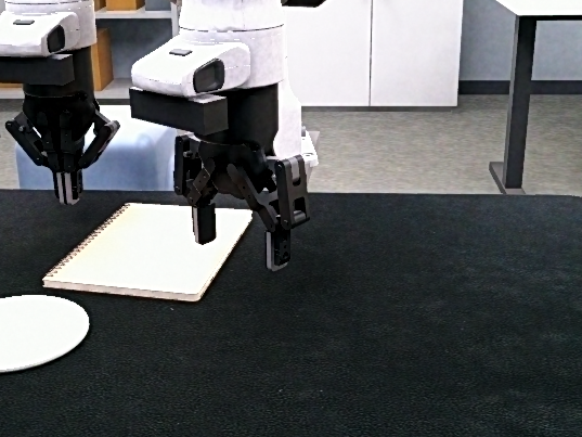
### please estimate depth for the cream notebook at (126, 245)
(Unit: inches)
33.4

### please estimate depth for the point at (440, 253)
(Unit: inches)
33.3

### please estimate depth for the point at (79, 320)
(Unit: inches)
27.7

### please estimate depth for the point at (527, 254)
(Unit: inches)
33.1

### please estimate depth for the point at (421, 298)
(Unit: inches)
29.6

